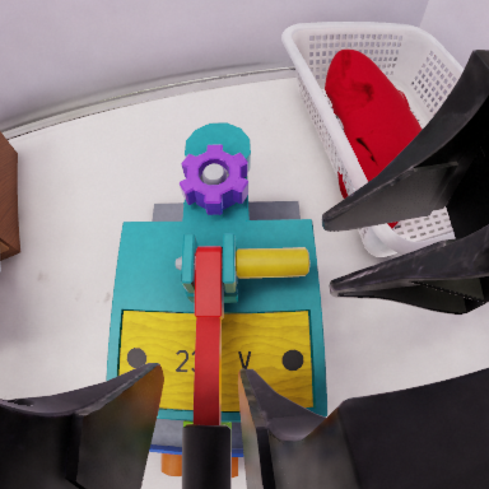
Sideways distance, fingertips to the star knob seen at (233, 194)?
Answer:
right by 1.3 centimeters
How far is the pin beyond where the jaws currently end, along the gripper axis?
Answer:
~6.1 centimeters
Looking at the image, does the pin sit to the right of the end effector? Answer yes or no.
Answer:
yes
